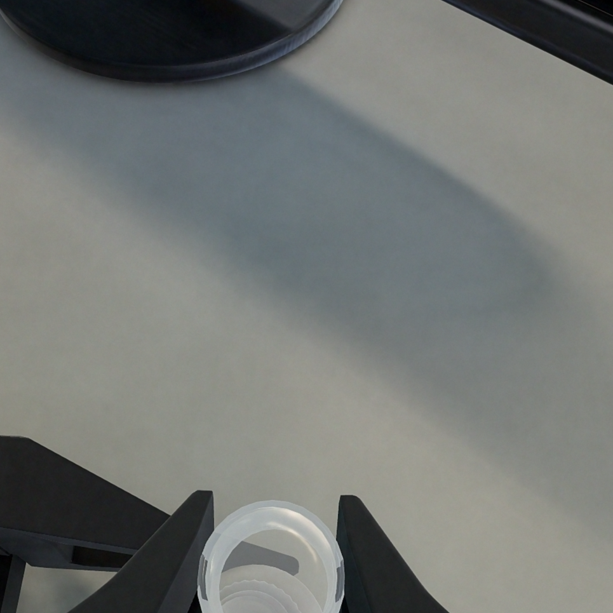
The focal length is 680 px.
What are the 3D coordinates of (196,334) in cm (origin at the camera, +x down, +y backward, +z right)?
(1.1, -27.9, -4.5)

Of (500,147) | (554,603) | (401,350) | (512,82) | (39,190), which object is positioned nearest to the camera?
(554,603)

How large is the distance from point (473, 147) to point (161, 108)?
0.512 feet

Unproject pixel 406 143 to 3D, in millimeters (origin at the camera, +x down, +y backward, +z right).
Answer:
(-80, -332, 49)

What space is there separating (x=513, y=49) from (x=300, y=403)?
0.235 m

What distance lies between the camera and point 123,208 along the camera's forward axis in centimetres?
30.7

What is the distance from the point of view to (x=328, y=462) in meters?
0.256

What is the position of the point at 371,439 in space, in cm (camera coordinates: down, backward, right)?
(5.1, -26.1, 2.5)

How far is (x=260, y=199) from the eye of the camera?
31.2 centimetres

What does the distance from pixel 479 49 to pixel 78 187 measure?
0.730ft

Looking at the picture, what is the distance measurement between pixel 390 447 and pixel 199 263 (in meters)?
0.113

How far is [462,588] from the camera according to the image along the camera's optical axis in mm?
237

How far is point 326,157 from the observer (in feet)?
1.068

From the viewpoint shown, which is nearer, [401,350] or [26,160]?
[401,350]

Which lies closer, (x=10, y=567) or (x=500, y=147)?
(x=10, y=567)

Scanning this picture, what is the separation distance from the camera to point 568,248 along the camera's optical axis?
30.7cm

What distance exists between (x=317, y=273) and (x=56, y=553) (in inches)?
6.34

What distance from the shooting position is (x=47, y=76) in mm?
343

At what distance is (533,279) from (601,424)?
0.068 meters

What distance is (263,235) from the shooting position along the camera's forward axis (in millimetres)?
303

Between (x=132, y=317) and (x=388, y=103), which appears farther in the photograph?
(x=388, y=103)

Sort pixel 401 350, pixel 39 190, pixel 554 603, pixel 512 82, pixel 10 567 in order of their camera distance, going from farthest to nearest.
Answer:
pixel 512 82, pixel 39 190, pixel 401 350, pixel 554 603, pixel 10 567

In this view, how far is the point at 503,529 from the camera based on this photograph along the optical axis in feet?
0.811
